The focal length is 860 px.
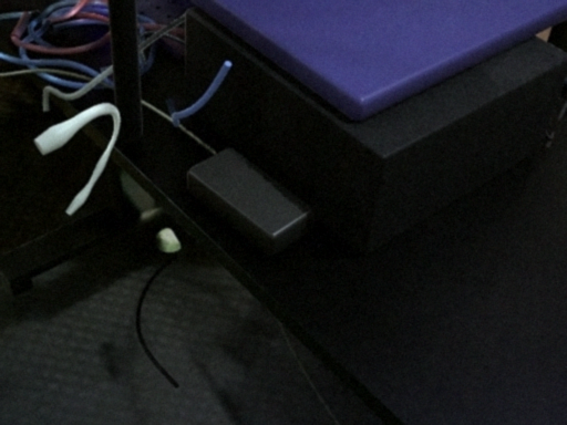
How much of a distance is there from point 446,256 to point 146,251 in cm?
108.3

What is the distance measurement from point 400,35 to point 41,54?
1.523 feet

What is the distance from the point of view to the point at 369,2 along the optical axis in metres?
0.906

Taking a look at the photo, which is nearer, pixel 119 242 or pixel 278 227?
pixel 278 227

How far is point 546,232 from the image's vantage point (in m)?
0.900

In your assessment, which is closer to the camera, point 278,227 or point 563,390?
point 563,390

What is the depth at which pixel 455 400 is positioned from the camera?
2.422 ft

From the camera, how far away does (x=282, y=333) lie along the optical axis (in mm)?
1704

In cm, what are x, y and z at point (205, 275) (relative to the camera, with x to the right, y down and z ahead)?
(-16.5, 13.2, 180.8)

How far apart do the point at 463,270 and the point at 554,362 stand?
0.127m

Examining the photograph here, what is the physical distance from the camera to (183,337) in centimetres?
168.5

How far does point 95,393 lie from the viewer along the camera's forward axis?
157.5 cm

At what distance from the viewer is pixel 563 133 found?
1.028 meters

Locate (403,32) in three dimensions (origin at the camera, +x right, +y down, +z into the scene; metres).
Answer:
(0.122, -0.182, 0.868)

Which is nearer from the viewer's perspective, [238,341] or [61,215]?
[238,341]

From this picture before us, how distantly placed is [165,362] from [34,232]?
0.454 metres

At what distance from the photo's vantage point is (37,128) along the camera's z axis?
83.34 inches
